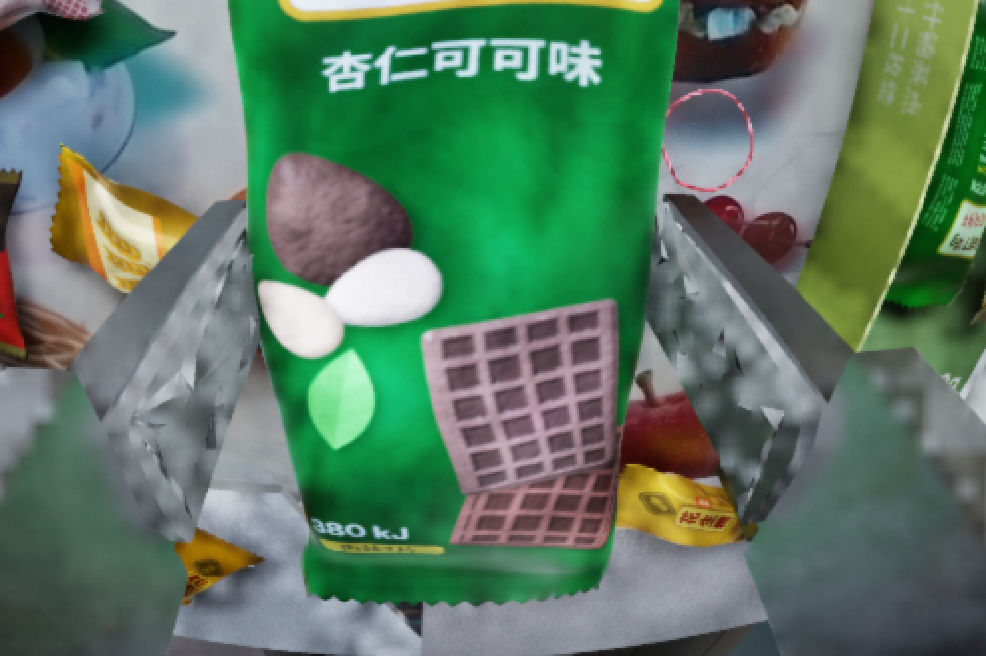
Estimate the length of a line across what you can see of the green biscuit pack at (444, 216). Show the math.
Physical size ≈ 4.7 cm
Edges: (246, 216), (654, 216)
Apparent size = 654 - 246 = 408 px
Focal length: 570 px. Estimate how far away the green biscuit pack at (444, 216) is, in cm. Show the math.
Depth = focal length · physical size / apparent size = 570 · 4.7 / 408 = 6.6 cm
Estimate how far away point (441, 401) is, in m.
0.069
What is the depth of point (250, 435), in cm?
19.0
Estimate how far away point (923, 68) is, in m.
0.103
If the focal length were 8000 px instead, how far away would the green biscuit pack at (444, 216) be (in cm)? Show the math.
Depth = focal length · physical size / apparent size = 8000 · 4.7 / 408 = 92.2 cm
